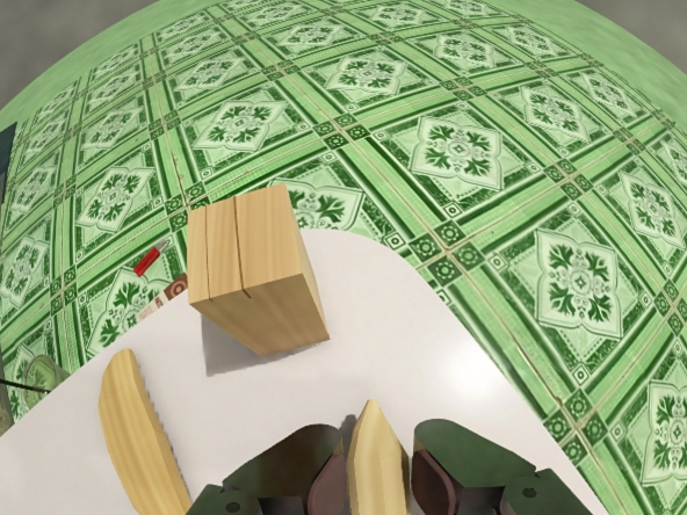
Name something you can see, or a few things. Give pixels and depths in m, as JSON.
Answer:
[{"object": "pale rectangular wood block", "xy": [244, 298], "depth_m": 0.131}]

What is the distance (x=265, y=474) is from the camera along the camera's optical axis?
0.10 metres

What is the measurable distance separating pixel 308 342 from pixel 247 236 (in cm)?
9.2

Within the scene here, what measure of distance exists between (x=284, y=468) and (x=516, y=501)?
8.0cm

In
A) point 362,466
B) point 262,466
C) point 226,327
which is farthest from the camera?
point 226,327

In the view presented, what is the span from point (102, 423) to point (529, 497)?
0.24m

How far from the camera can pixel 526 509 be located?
2.70 inches

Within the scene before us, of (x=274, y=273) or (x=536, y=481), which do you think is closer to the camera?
(x=536, y=481)

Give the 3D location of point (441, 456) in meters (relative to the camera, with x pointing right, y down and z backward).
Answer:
(0.036, 0.073, -0.105)

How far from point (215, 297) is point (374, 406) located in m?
0.09

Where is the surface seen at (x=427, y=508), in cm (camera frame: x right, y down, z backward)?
(3.2, 9.9, -10.4)

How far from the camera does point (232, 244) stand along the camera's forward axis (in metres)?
0.13

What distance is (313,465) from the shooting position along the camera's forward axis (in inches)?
4.16

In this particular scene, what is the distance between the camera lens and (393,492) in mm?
119

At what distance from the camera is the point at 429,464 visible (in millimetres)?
104

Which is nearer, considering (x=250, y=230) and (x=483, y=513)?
(x=483, y=513)

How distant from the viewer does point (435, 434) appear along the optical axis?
0.395 feet

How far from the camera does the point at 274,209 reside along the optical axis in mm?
141
